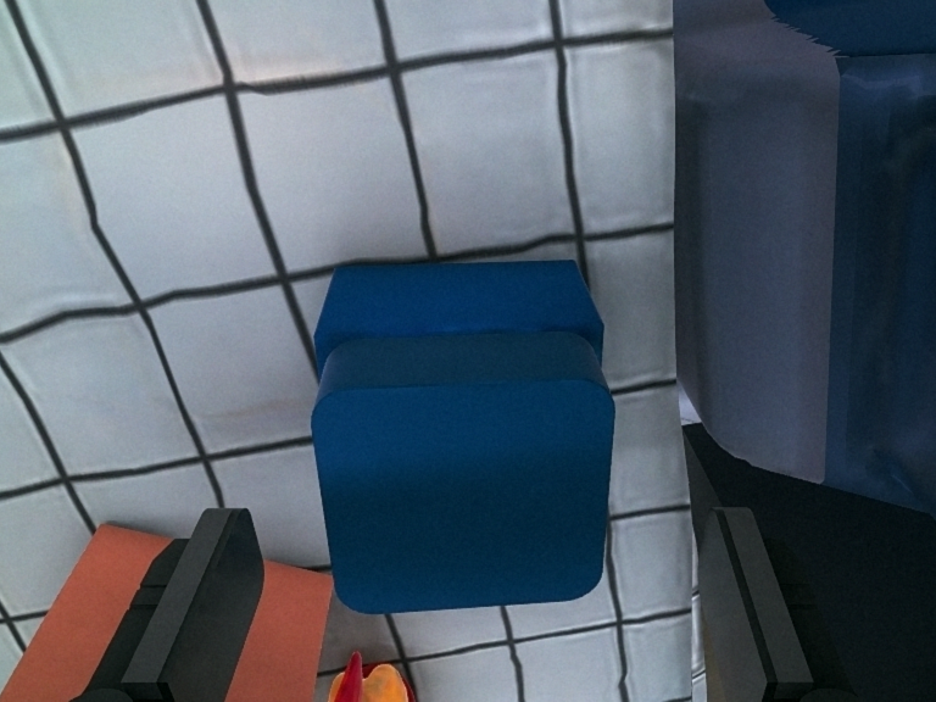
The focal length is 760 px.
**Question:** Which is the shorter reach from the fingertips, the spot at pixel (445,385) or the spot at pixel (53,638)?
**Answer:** The spot at pixel (445,385)

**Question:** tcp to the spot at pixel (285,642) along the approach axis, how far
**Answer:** 23 millimetres

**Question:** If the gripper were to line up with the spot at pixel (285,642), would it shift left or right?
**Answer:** Left

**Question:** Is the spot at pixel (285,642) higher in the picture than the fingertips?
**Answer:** No

